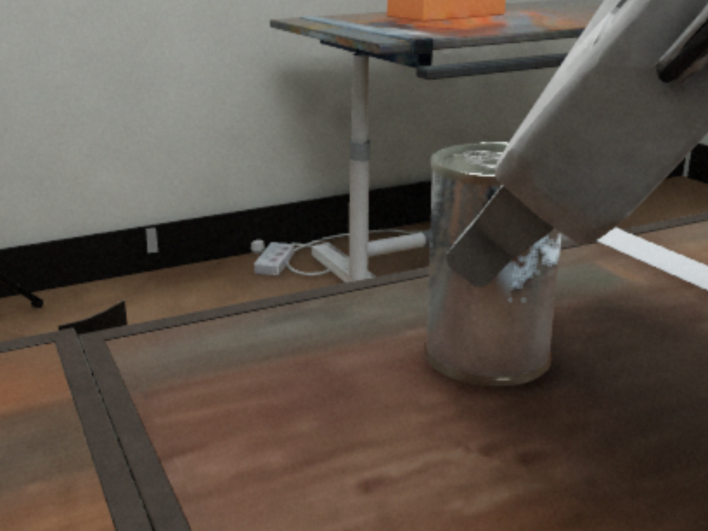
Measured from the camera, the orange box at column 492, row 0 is 2.2 m away.
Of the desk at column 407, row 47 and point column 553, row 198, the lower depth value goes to point column 553, row 198.
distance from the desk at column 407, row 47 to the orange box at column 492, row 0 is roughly 0.6 m
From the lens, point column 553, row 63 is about 1.8 m away.
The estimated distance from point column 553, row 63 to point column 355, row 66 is 0.5 m.
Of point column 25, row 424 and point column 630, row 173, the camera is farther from point column 25, row 424.
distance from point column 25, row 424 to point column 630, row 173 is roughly 0.2 m
